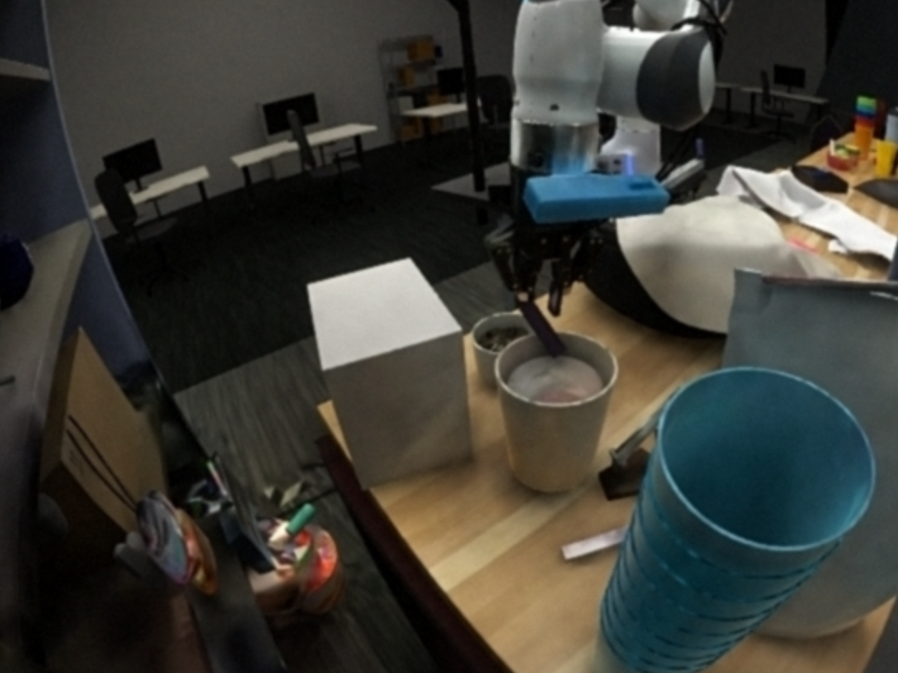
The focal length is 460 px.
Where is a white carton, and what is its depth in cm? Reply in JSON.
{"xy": [389, 415], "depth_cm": 37.1}
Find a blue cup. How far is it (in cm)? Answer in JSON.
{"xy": [764, 440], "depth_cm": 15.0}
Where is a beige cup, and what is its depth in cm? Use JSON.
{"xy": [543, 434], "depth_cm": 33.4}
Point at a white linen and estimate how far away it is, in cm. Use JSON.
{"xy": [845, 225], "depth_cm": 76.9}
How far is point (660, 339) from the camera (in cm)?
56.1
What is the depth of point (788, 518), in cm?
13.8
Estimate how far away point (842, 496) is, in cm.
10.6
